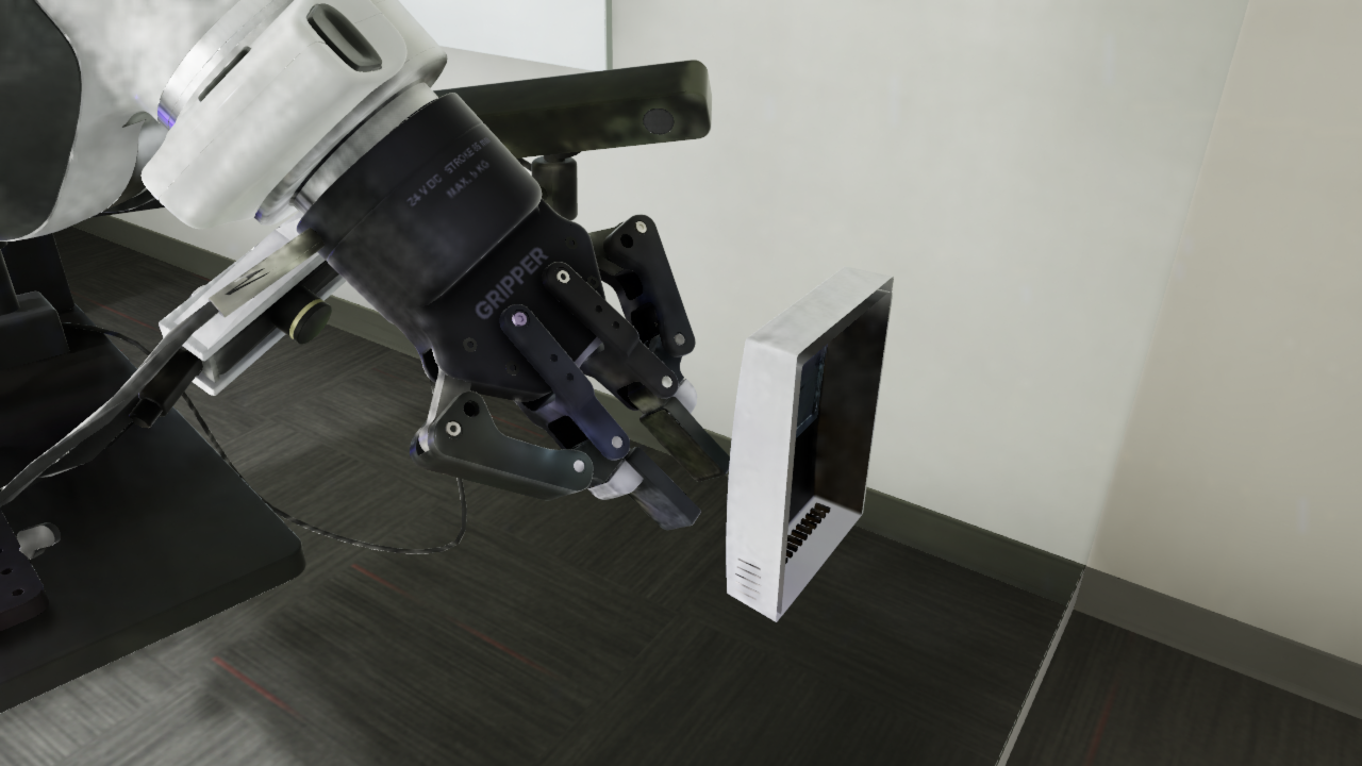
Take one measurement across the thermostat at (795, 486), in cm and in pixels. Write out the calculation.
Real span ≈ 13.2 cm
Edge pixels: (777, 621), (823, 280)
Apparent span = √((823 − 777)² + (621 − 280)²) = 344 px
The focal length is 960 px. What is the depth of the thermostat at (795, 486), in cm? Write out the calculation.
Depth = focal length × real span / apparent span = 960 × 13.2 / 344 = 36.8 cm
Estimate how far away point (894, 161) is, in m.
1.682
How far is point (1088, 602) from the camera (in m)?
1.817
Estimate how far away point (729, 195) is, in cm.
190.0
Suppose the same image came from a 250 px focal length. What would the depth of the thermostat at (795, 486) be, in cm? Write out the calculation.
Depth = focal length × real span / apparent span = 250 × 13.2 / 344 = 9.6 cm
